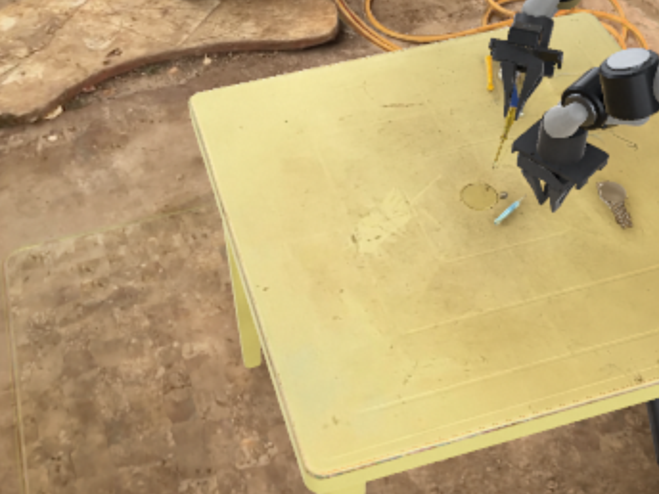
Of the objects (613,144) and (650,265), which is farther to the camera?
(613,144)

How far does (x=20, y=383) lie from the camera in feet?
6.503

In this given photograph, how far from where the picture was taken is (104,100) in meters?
2.530

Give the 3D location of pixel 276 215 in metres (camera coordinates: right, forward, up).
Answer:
(-0.071, 1.336, 0.043)

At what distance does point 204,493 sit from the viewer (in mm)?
1820

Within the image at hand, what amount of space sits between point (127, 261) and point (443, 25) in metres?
1.128

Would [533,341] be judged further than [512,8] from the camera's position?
No

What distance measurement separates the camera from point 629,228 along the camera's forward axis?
1.306 m

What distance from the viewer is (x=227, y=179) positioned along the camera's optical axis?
1.384m

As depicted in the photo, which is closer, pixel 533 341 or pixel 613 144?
pixel 533 341

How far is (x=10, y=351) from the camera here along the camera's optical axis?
2.033 meters

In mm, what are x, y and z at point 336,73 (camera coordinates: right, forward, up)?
(10, 1529, 269)

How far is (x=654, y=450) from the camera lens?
1.856m

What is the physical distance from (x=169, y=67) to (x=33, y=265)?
71.8 centimetres

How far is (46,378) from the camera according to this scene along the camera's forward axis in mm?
1988

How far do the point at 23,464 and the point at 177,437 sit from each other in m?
0.289

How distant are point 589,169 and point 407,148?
1.021 feet
